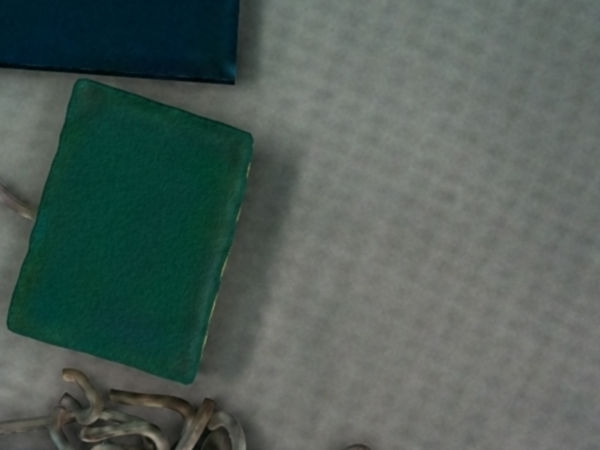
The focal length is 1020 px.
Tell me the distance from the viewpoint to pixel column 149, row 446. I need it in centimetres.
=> 36.5 centimeters
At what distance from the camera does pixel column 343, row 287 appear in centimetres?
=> 37.6 centimeters
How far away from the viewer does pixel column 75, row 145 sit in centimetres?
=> 34.0 centimeters
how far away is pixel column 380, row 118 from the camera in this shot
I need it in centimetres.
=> 37.7 centimeters
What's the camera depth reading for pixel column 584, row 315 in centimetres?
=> 38.1 centimeters
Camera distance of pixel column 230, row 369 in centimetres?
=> 37.3 centimeters
